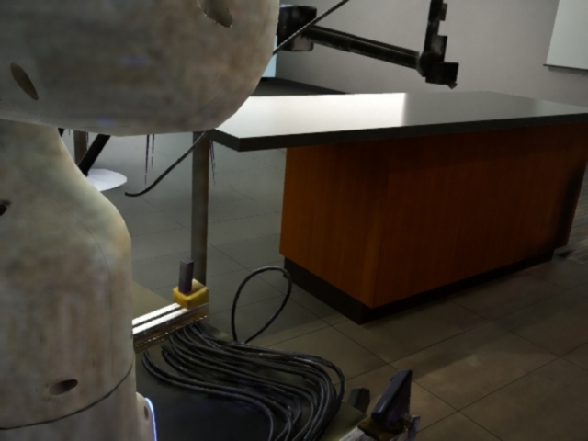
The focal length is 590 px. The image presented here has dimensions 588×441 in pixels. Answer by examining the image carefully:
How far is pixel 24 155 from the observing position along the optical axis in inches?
11.73

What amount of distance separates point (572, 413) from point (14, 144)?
77.65 inches

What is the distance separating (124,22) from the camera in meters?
0.190

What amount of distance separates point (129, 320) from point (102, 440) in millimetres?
63

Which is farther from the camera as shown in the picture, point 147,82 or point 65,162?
point 65,162

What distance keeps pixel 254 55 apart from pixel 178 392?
0.414 m

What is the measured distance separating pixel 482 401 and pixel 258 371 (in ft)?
4.906

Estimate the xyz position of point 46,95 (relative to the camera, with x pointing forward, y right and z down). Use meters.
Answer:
(0.215, -0.090, -0.046)

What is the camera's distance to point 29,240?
26.3 cm

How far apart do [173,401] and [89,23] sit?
0.424 metres

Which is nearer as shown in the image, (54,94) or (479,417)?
(54,94)

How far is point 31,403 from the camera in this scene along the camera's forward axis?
10.87 inches

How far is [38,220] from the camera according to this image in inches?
10.68

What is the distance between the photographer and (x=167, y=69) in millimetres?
199

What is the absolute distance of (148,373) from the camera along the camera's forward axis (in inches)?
22.86

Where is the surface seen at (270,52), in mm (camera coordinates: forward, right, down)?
(239, -10, -68)

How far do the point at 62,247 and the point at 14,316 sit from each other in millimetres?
36

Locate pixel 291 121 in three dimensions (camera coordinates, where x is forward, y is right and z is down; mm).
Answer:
(1884, -7, -316)

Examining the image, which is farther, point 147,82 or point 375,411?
point 375,411

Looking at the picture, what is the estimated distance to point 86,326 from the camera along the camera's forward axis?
0.281 meters

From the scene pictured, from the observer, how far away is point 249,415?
1.746 feet

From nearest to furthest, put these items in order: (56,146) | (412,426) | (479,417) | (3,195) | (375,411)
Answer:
(3,195)
(56,146)
(375,411)
(412,426)
(479,417)

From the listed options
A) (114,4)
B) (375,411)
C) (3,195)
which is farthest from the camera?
(375,411)
